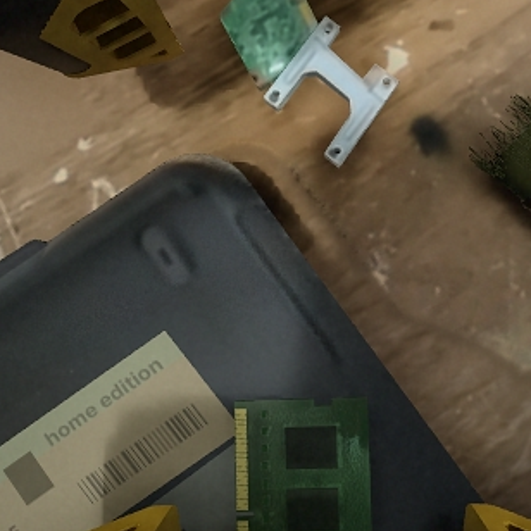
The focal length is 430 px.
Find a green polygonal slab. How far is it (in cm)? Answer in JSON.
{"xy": [276, 31], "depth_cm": 13.2}
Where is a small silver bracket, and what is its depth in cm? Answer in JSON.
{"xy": [366, 109], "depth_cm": 13.1}
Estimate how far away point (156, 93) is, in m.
0.14
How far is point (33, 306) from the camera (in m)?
0.10
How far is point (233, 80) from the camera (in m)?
0.14
